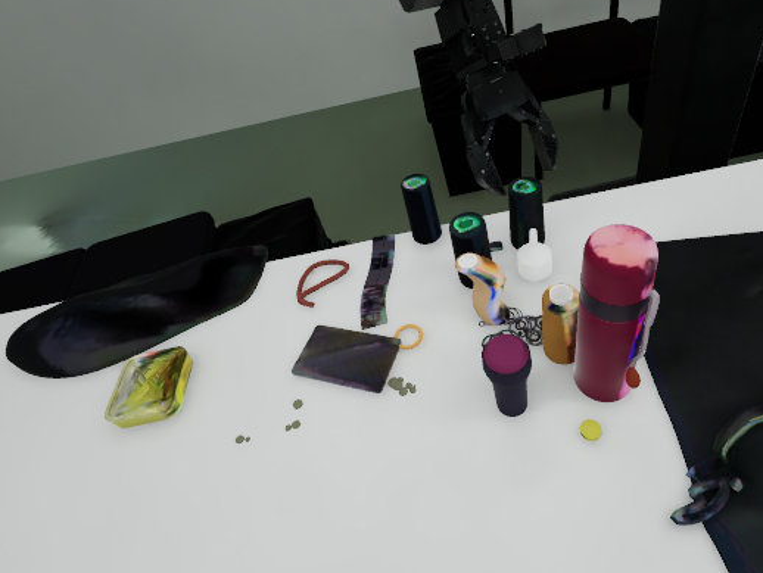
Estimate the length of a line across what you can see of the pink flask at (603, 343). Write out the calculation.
Actual size ≈ 7.1 cm
Opposite edges: (576, 340), (646, 348)
Apparent size = √((646 - 576)² + (348 - 340)²) = 70 px
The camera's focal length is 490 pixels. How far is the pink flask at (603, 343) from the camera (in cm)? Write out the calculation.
Distance = focal length × actual size / apparent size = 490 × 7.1 / 70 = 49.7 cm
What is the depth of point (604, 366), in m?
0.525
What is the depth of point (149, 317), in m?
0.782
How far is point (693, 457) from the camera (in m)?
0.514
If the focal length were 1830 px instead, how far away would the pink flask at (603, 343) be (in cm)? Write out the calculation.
Distance = focal length × actual size / apparent size = 1830 × 7.1 / 70 = 185.6 cm
